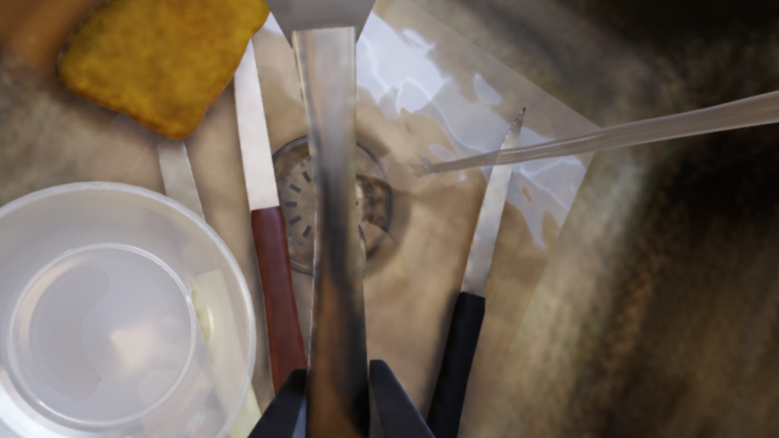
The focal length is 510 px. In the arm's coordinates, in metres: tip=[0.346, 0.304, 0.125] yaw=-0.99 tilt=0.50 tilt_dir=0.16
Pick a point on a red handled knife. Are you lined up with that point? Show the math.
Red handled knife: at (279, 301)
Going straight down, the gripper lands at: (277, 289)
Gap right in the picture ≈ 0.000 m
Gap up in the picture ≈ -0.005 m
Picture right, in the arm's axes = (cos(yaw), sin(yaw)) = (cos(-0.99), sin(-0.99)) = (0.549, -0.836)
Picture up, in the arm's axes = (-sin(yaw), cos(yaw)) = (0.836, 0.549)
Move = gap right × picture right + gap up × picture up = 0.000 × (0.549, -0.836) + (-0.005) × (0.836, 0.549) = (-0.004, -0.003) m
New position = tip + move = (0.346, 0.304) + (-0.004, -0.003) = (0.342, 0.301) m
Distance to move = √((-0.004)² + (-0.003)²) = 0.005 m
Lined up (within 0.02 m)? 0.005 < 0.02, so yes
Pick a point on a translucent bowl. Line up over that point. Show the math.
Translucent bowl: at (104, 416)
Going straight down, the gripper lands at: (277, 289)
Gap right in the picture ≈ -0.071 m
Gap up in the picture ≈ -0.050 m
Picture right, in the arm's axes = (cos(yaw), sin(yaw)) = (cos(-0.99), sin(-0.99)) = (0.549, -0.836)
Picture up, in the arm's axes = (-sin(yaw), cos(yaw)) = (0.836, 0.549)
Move = gap right × picture right + gap up × picture up = -0.071 × (0.549, -0.836) + (-0.050) × (0.836, 0.549) = (-0.081, 0.032) m
New position = tip + move = (0.346, 0.304) + (-0.081, 0.032) = (0.265, 0.336) m
Distance to move = √((-0.081)² + 0.032²) = 0.087 m
Lined up already (within 0.02 m)? 0.087 ≥ 0.02, so no
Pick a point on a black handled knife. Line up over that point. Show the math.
Black handled knife: at (460, 355)
Going straight down, the gripper lands at: (277, 289)
Gap right in the picture ≈ 0.090 m
Gap up in the picture ≈ -0.033 m
Picture right, in the arm's axes = (cos(yaw), sin(yaw)) = (cos(-0.99), sin(-0.99)) = (0.549, -0.836)
Picture up, in the arm's axes = (-sin(yaw), cos(yaw)) = (0.836, 0.549)
Move = gap right × picture right + gap up × picture up = 0.090 × (0.549, -0.836) + (-0.033) × (0.836, 0.549) = (0.022, -0.093) m
New position = tip + move = (0.346, 0.304) + (0.022, -0.093) = (0.368, 0.211) m
Distance to move = √(0.022² + (-0.093)²) = 0.096 m
Lined up already (within 0.02 m)? 0.096 ≥ 0.02, so no
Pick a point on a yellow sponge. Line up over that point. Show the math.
Yellow sponge: at (180, 65)
Going straight down, the gripper lands at: (277, 289)
Gap right in the picture ≈ -0.045 m
Gap up in the picture ≈ 0.097 m
Picture right, in the arm's axes = (cos(yaw), sin(yaw)) = (cos(-0.99), sin(-0.99)) = (0.549, -0.836)
Picture up, in the arm's axes = (-sin(yaw), cos(yaw)) = (0.836, 0.549)
Move = gap right × picture right + gap up × picture up = -0.045 × (0.549, -0.836) + 0.097 × (0.836, 0.549) = (0.056, 0.091) m
New position = tip + move = (0.346, 0.304) + (0.056, 0.091) = (0.402, 0.395) m
Distance to move = √(0.056² + 0.091²) = 0.107 m
Lined up already (within 0.02 m)? 0.107 ≥ 0.02, so no
